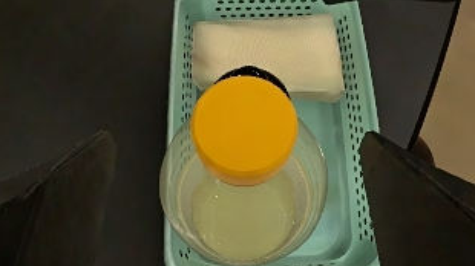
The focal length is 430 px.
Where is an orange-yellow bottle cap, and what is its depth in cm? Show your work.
Position in the image: (230, 138)
Edges: (243, 76), (243, 184)
Apparent size = 184 − 76 = 108 px
Actual size ≈ 3.4 cm
Distance from the camera = focal length × actual size / apparent size = 430 × 3.4 / 108 = 13.5 cm
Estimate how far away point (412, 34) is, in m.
0.45
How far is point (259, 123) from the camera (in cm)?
12.7
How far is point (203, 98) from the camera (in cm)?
13.0
